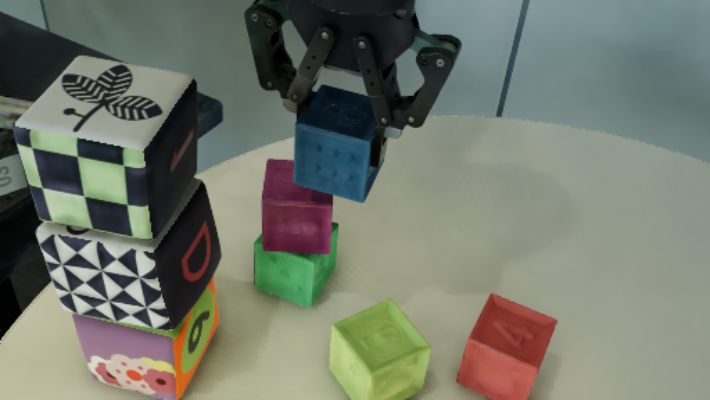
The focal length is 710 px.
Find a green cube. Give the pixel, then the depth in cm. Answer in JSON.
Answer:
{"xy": [284, 279], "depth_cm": 59.9}

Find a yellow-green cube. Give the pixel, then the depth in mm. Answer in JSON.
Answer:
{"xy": [388, 353], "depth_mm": 509}

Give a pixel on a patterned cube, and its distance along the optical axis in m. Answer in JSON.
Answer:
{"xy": [71, 149], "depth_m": 0.380}

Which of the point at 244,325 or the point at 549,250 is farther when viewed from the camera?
the point at 549,250

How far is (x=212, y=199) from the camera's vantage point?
0.701 meters

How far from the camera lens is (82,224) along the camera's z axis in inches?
16.48

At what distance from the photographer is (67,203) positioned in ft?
1.336

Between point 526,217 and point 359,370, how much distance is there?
285 mm

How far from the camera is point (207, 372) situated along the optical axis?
1.794 feet

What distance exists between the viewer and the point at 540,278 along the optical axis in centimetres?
65.1

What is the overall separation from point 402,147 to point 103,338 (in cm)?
40.7

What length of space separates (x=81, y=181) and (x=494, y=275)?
15.30 inches

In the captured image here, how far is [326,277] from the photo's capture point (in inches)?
24.67

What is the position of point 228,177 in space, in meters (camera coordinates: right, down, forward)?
(-0.131, -0.024, 0.729)

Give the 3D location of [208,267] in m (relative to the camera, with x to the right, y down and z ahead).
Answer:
(-0.103, 0.047, 0.495)

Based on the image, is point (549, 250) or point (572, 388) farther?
point (549, 250)

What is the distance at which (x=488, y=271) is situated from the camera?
65.3 cm

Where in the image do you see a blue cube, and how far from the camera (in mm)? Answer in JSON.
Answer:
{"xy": [345, 138], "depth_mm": 473}

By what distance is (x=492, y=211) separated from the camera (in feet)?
2.356

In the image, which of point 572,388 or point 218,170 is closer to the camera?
point 572,388

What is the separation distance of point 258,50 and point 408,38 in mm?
103

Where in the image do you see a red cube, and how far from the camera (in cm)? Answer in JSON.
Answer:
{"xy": [516, 340], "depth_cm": 52.4}
